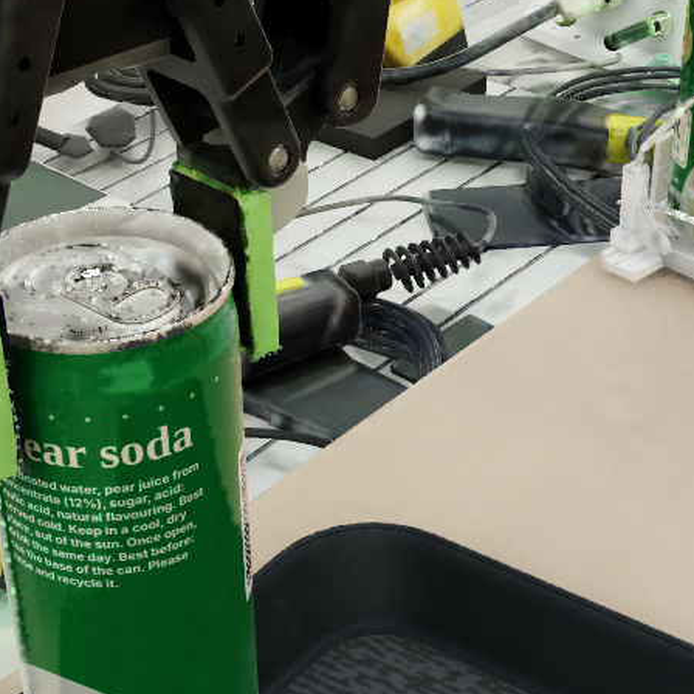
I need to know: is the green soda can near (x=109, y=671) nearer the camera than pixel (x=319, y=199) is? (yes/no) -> Yes
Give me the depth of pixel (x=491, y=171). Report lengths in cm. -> 109.1 cm
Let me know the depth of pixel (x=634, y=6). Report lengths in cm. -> 117.0 cm
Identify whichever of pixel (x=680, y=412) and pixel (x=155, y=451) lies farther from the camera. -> Pixel (x=680, y=412)
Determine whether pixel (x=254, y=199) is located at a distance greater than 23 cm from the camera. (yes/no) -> Yes
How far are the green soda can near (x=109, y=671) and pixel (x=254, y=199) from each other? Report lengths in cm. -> 10.0 cm
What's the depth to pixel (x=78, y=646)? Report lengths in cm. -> 33.2 cm
